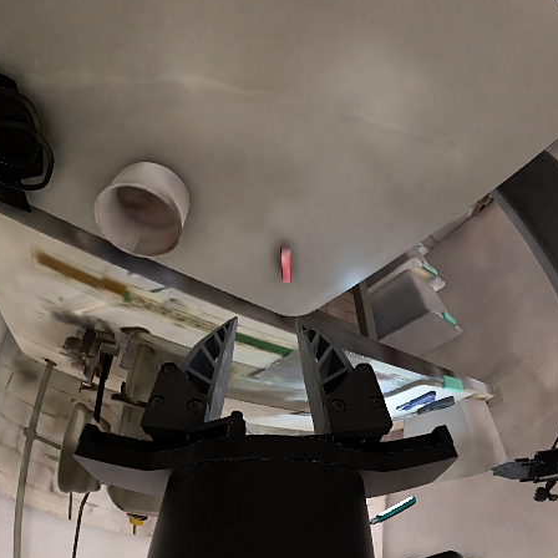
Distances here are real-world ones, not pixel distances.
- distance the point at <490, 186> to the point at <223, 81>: 19.3 centimetres
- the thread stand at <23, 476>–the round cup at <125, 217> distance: 58.0 centimetres
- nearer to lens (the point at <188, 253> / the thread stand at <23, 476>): the point at <188, 253>
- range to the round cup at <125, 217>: 18.4 centimetres
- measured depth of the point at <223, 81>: 12.1 centimetres
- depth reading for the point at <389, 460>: 7.5 centimetres
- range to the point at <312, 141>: 15.0 centimetres
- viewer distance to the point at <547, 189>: 21.2 centimetres
